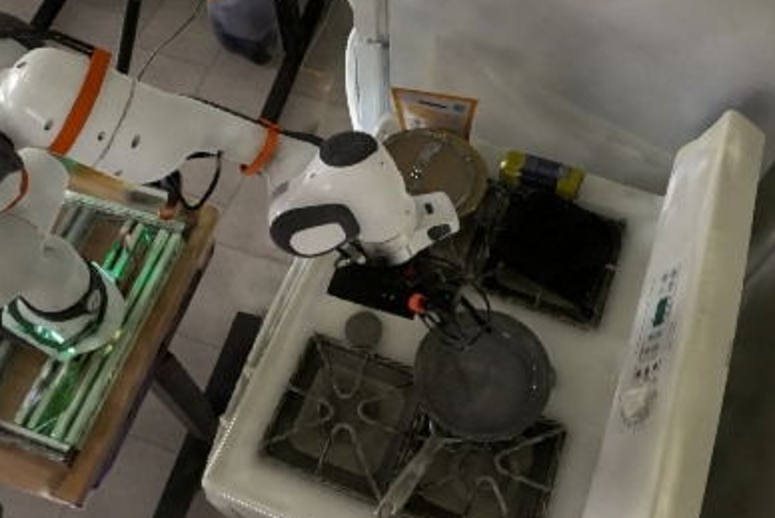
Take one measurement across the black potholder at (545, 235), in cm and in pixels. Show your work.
Physical size ≈ 17.2 cm
Edge pixels: (515, 215), (601, 272)
Size in the image = √((601 - 515)² + (272 - 215)²) = 103 px
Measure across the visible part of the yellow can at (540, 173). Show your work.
Physical size ≈ 14.2 cm
Edge pixels: (501, 163), (581, 185)
Size in the image = √((581 - 501)² + (185 - 163)²) = 83 px
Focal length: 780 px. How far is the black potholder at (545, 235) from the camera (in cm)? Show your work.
Distance = focal length · physical size / size in the image = 780 · 17.2 / 103 = 130.3 cm
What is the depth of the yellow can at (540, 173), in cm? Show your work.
Distance = focal length · physical size / size in the image = 780 · 14.2 / 83 = 133.4 cm
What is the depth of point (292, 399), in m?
1.245
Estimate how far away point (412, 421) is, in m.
1.217
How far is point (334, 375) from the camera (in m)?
1.272
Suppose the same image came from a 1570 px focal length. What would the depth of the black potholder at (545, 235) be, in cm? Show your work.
Distance = focal length · physical size / size in the image = 1570 · 17.2 / 103 = 262.2 cm
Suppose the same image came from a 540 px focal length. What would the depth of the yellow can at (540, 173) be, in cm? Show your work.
Distance = focal length · physical size / size in the image = 540 · 14.2 / 83 = 92.4 cm
